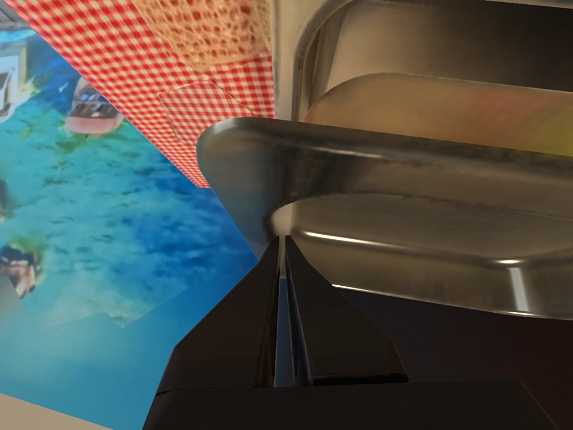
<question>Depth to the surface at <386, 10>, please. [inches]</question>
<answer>The depth is 5.2 inches.</answer>
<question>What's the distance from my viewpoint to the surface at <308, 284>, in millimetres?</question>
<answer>Depth: 66 millimetres.</answer>
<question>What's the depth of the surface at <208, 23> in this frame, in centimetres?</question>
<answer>I'd say 18.1 centimetres.</answer>
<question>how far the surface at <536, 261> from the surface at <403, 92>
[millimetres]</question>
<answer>Close to 310 millimetres.</answer>
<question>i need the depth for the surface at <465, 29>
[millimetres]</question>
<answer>The depth is 134 millimetres.</answer>
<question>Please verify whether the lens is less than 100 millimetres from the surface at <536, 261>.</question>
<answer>no</answer>
